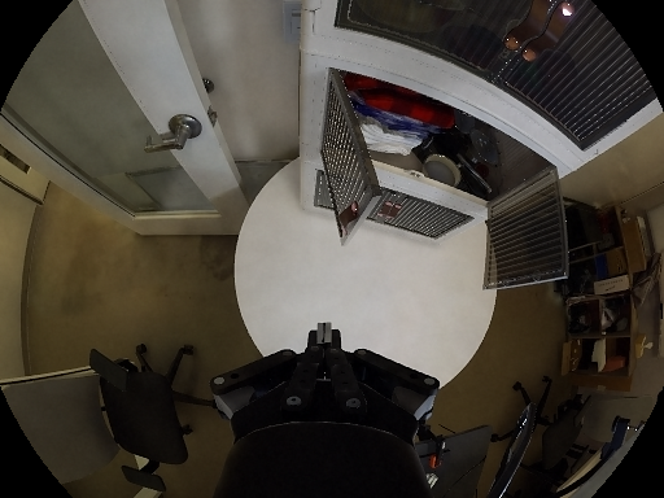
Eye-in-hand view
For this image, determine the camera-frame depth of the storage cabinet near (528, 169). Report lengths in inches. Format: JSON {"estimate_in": 15.2}
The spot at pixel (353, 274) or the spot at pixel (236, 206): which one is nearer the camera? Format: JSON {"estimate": "spot at pixel (353, 274)"}
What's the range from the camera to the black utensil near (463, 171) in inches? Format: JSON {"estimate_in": 19.4}
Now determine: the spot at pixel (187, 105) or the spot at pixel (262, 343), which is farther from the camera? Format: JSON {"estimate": "spot at pixel (262, 343)"}
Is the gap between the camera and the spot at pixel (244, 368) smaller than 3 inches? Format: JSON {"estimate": false}
